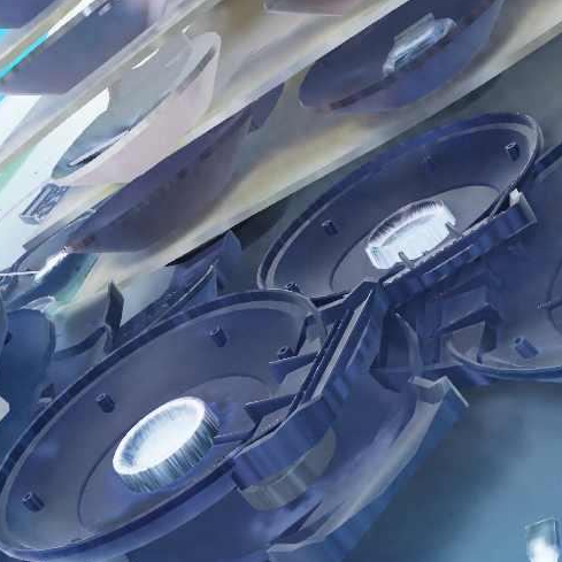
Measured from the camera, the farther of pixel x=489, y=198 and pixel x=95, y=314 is pixel x=95, y=314.
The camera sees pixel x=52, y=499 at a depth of 30.3 cm.
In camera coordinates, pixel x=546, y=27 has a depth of 34.8 cm.
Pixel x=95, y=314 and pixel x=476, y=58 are 19.9 cm apart.
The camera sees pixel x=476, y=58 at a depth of 37.2 cm.
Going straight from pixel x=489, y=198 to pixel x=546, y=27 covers 6.4 cm.
